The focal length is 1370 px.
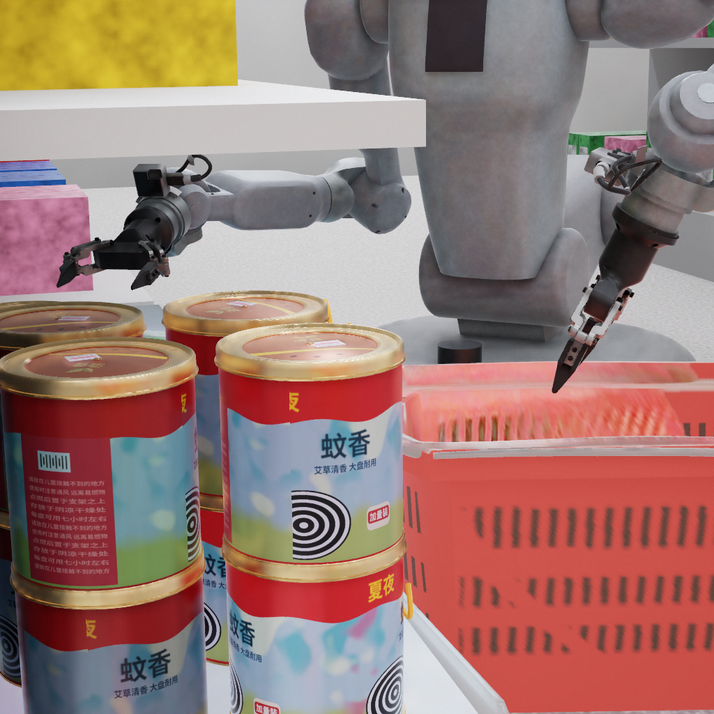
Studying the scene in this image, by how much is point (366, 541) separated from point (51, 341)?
278 mm

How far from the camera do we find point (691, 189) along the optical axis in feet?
4.355

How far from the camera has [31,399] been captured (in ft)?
2.893

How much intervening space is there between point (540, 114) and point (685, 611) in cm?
68.4

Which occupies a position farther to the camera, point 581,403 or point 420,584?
point 581,403

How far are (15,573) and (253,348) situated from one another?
22.4cm

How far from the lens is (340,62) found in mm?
1906

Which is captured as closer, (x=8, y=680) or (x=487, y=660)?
(x=8, y=680)

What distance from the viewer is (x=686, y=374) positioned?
1611mm

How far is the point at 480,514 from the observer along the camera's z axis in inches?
51.98

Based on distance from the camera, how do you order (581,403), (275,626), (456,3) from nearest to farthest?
(275,626) → (581,403) → (456,3)

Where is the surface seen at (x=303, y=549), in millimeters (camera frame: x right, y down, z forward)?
(-37, 133, 940)

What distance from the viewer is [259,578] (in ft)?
3.137

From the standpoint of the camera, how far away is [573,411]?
1599 mm

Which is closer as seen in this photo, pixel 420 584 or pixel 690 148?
pixel 690 148

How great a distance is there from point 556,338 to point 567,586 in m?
0.674

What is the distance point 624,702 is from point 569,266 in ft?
2.190

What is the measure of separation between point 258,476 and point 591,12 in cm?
98.8

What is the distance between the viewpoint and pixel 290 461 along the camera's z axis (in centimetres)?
92.7

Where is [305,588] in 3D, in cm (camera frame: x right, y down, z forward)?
(-3.5, 16.1, 94.6)

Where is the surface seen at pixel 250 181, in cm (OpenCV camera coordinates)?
(-15.3, -25.2, 196.6)

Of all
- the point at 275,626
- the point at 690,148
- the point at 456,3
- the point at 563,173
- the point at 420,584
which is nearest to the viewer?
the point at 275,626

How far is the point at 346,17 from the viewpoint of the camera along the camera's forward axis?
1.852 meters
